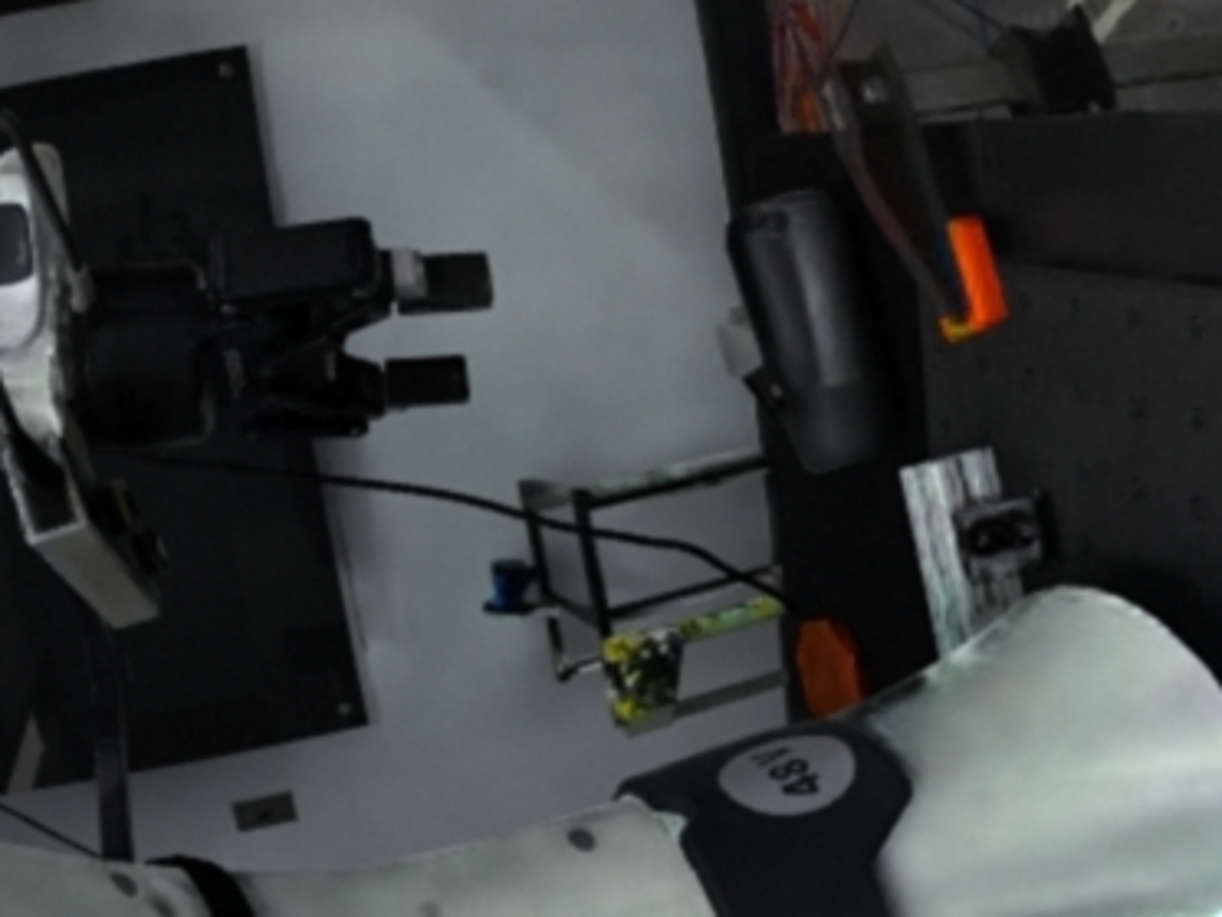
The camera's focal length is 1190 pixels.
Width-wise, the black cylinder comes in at 48 millimetres.
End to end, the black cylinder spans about 112 millimetres.
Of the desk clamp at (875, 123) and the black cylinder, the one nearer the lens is the desk clamp.
